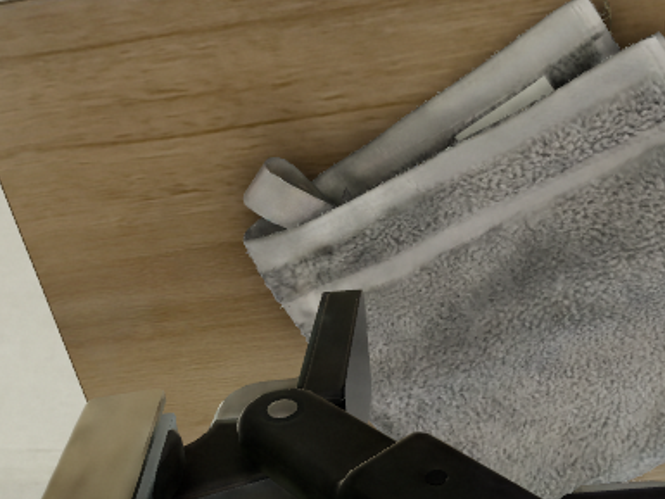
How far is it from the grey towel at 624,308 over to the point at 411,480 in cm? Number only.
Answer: 24.0
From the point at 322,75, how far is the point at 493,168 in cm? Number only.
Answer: 7.2
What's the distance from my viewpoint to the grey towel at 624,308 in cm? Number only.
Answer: 30.6
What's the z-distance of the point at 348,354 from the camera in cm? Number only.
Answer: 12.9
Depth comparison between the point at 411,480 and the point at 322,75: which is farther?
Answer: point at 322,75
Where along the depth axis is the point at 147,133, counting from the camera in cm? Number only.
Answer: 32.3
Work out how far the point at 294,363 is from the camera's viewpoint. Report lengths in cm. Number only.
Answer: 36.1
